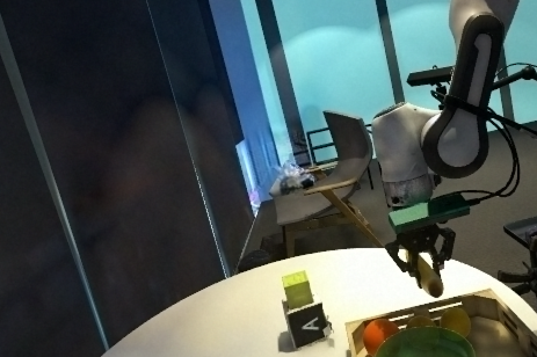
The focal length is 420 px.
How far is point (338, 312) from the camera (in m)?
0.969
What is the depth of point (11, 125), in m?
1.159
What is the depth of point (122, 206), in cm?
166.9
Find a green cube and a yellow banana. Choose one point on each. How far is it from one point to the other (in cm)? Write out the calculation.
Green cube: at (298, 294), depth ≈ 87.1 cm
Yellow banana: at (428, 274), depth ≈ 80.1 cm
Gap across the image ≈ 26.1 cm
Depth gap = 87.1 - 80.1 = 7.0 cm
Total distance = sqrt(gap across the image^2 + depth gap^2) = sqrt(26.1^2 + 7.0^2) = 27.0 cm
